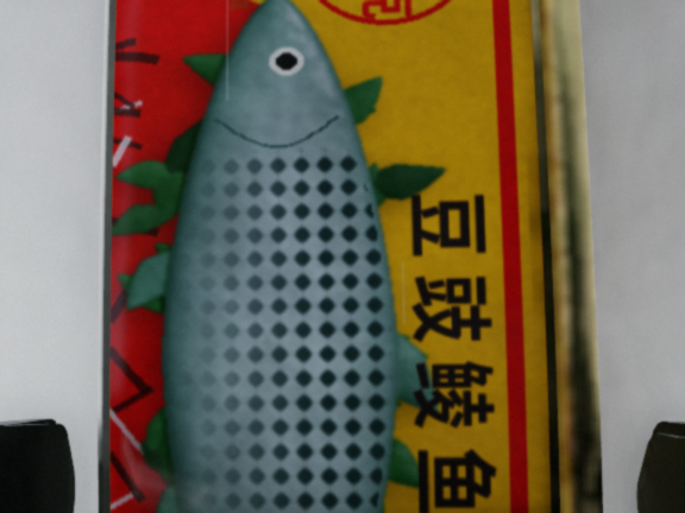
Q: Could you estimate how far the point at (684, 150) is from the camera? Tell me briefly.
A: About 16.5 cm.
Q: Does the point at (603, 65) or the point at (310, 219) sit farther from the camera? Answer in a sentence.
A: That's the point at (603, 65).
Q: Order the point at (94, 485) and the point at (586, 510) by distance to the camera: which is closest? Tell me briefly.
A: The point at (586, 510).
Q: How far off is the point at (209, 449) from whoever took this picture? Tell me briefly.
A: Roughly 8.7 cm from the viewpoint.
Q: Distance from camera to the point at (384, 268): does it exceed 20 cm?
A: no
Q: Can you measure the point at (586, 510) to the point at (603, 65)? Answer in a sentence.
A: It comes to 10.0 cm.
